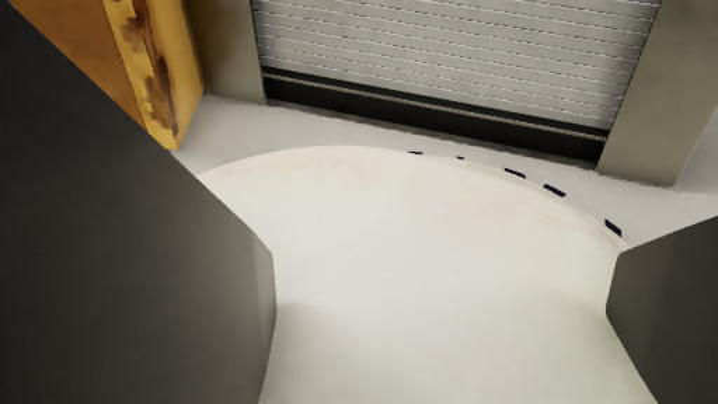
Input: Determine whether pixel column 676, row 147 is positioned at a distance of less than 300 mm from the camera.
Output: yes
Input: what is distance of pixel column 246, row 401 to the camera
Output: 75 mm
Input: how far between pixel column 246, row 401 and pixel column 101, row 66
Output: 115 mm
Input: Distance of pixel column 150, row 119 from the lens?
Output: 170 mm
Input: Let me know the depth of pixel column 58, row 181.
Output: 32 mm
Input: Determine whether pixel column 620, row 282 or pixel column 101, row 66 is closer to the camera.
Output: pixel column 620, row 282
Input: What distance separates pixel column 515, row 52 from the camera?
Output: 156 mm
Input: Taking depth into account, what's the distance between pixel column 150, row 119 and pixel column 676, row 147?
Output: 140 mm
